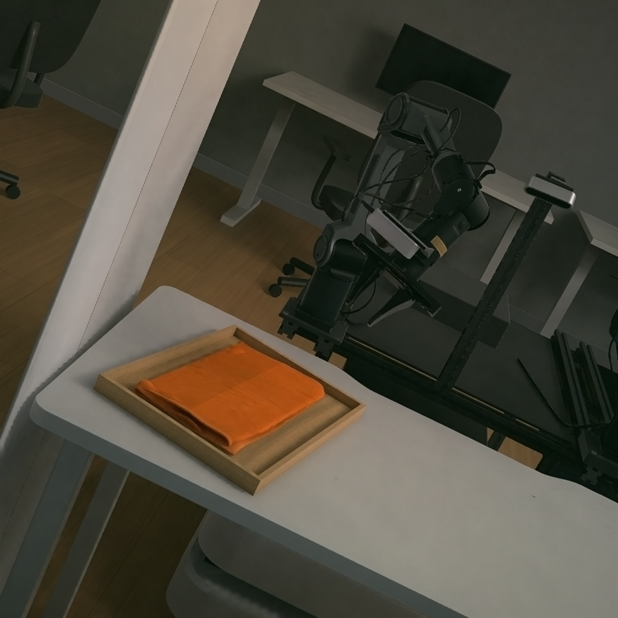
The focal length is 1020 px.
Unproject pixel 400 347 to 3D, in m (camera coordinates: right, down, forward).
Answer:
(0.184, 0.078, 2.060)

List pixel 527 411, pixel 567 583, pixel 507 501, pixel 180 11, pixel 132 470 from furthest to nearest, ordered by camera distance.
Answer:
pixel 527 411 → pixel 507 501 → pixel 567 583 → pixel 132 470 → pixel 180 11

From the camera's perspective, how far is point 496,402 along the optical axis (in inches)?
79.39

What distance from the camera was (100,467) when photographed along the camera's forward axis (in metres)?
2.64

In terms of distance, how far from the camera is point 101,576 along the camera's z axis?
2.26m

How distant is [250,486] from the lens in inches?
52.23

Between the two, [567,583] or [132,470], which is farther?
[567,583]

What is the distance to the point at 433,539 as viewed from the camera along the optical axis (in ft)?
4.70

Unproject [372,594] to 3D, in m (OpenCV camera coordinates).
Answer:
(0.125, 0.566, 2.030)

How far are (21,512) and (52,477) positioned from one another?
1.144 feet

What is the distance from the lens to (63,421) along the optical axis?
1299mm

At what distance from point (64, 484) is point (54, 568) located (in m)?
0.92

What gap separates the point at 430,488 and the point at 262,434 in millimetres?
296

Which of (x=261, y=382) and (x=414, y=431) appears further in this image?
(x=414, y=431)

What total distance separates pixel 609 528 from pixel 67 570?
1.00 metres

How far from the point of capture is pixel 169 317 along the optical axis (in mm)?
1733

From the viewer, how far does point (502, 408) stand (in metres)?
2.00

